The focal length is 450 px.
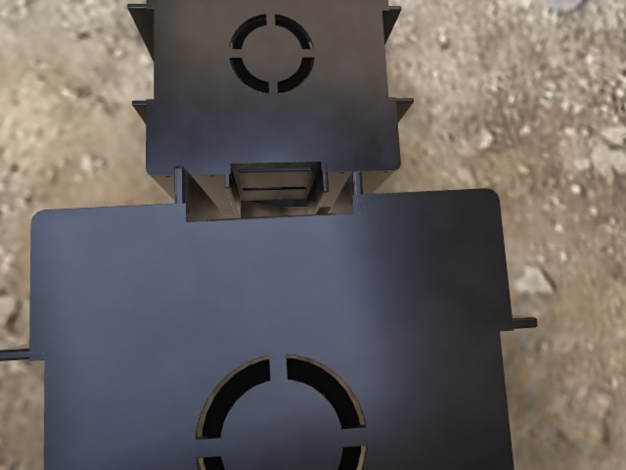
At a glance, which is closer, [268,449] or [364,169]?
[268,449]

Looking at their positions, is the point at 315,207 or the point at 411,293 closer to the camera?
the point at 411,293

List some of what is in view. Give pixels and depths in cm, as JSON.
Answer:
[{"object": "black plastic electrical box", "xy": [188, 283], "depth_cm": 5.9}]

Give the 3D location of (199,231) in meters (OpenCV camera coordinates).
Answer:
(-0.015, 0.000, 0.060)

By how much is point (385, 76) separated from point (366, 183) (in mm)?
29

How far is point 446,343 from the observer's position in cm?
6.1

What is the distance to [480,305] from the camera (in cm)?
6.1

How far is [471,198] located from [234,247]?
3.4 centimetres

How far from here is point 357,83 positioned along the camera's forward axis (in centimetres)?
11.8

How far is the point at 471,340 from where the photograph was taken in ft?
0.200

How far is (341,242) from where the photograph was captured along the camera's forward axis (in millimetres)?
61

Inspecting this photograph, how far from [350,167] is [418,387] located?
6.6 cm

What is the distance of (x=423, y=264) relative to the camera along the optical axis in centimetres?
6.2

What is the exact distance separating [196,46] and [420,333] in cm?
9.3

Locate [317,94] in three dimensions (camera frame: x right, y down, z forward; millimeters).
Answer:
(1, -36, 116)

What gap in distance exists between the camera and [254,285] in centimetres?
6.0

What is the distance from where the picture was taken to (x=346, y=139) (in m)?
0.115
